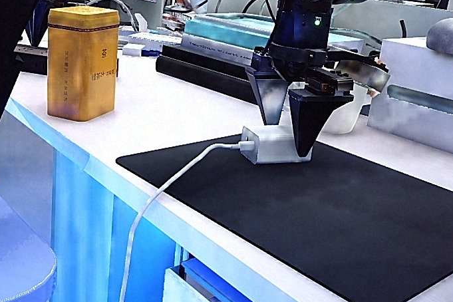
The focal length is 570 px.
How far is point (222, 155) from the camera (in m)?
0.621
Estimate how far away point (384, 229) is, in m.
0.481
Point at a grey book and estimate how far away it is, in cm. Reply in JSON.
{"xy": [207, 48], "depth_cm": 96.7}
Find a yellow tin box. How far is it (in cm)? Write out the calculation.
Pixel: (79, 88)
Opposite edges: (82, 121), (83, 28)
Apparent span = sqrt((83 - 82)**2 + (121 - 28)**2) = 93 px
True span ~ 11.3 cm
Distance from the camera = focal length * true span / apparent span = 570 * 11.3 / 93 = 69.3 cm
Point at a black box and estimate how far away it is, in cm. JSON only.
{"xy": [199, 74], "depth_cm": 93.6}
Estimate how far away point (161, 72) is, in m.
1.010
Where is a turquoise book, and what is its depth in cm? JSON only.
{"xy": [217, 32], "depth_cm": 95.8}
